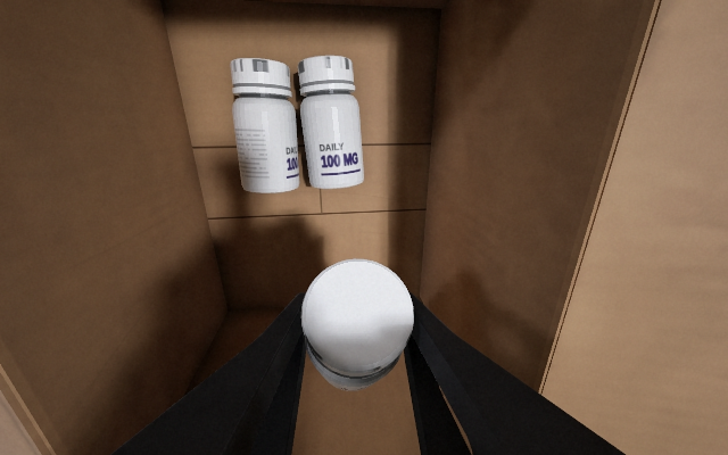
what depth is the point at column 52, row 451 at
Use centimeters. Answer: Around 9.4cm
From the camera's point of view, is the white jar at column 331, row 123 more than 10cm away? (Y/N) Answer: Y
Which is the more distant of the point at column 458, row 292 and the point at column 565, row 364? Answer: The point at column 458, row 292
